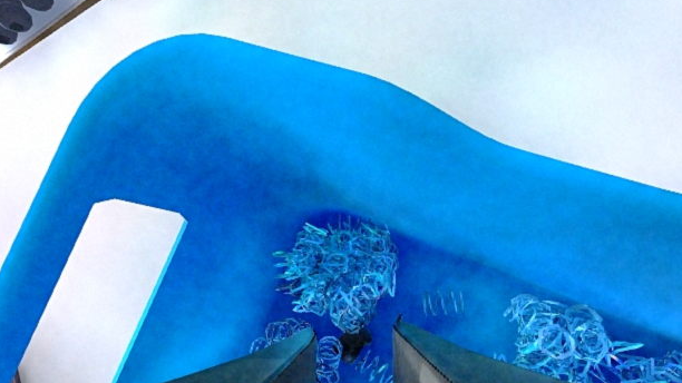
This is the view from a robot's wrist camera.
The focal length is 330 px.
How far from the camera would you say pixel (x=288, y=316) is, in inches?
4.3 in
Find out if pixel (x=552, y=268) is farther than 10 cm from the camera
no
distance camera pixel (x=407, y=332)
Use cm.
7.0 cm
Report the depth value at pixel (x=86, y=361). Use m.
0.135 m
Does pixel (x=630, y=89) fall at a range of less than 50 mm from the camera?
no
